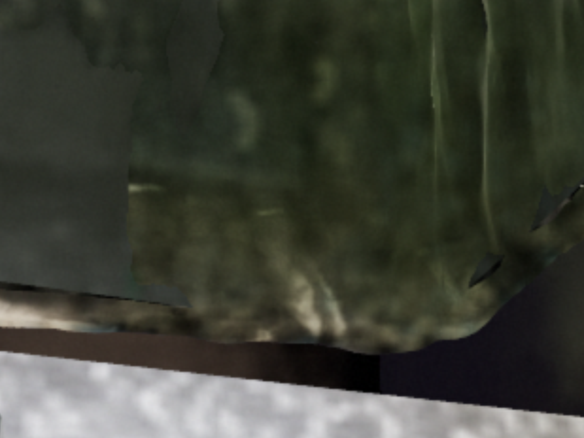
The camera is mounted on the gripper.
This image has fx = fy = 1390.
Query: What's the depth of the bin liner bag at pixel <403, 102> in this frame in centimeters? Round it.
Result: 72cm
Query: Looking at this photo, what's the depth of the spot at <348, 165> in centimeters? Round it.
Result: 72cm
Query: how far is it the bin liner bag at pixel <403, 102> to the spot at <227, 12>
[centimeters] Round it.
Result: 11cm
